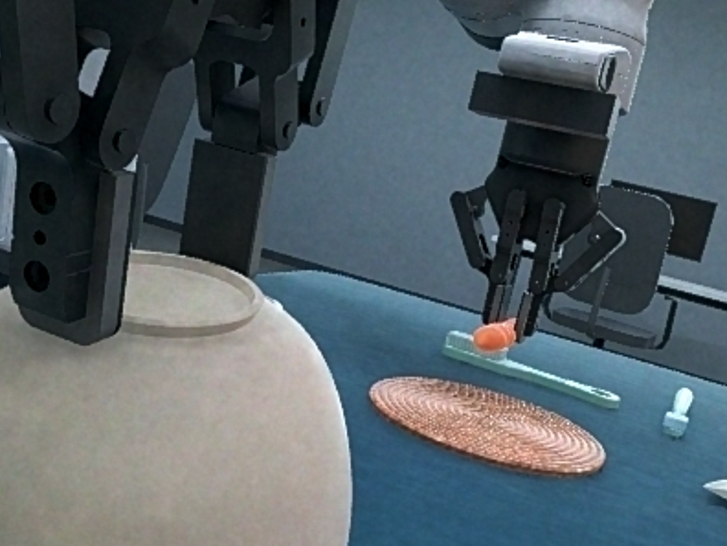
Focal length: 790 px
Q: Do you think the spot at (404, 368) or the spot at (208, 225) is closer to the camera?
A: spot at (208, 225)
Q: How far back from the lens is the coaster at (500, 418), in cm? Round it.
A: 54
Q: Work out how far the spot at (577, 515) is from the camera's viewpoint. (in cm) Round it.
A: 41
Q: Estimate how far the coaster at (500, 418) lies from the spot at (289, 107) in the physical scene. (in cm) Round it.
A: 37
Q: Would you say the spot at (458, 401) is behind the spot at (289, 107), depth-wise, from the camera's view?
A: Yes.
Q: What's the range from the camera to the spot at (274, 427), in cm? Round it.
A: 18
Q: Find out if the spot at (417, 394) is farther than 40 centimetres from the camera
A: Yes.
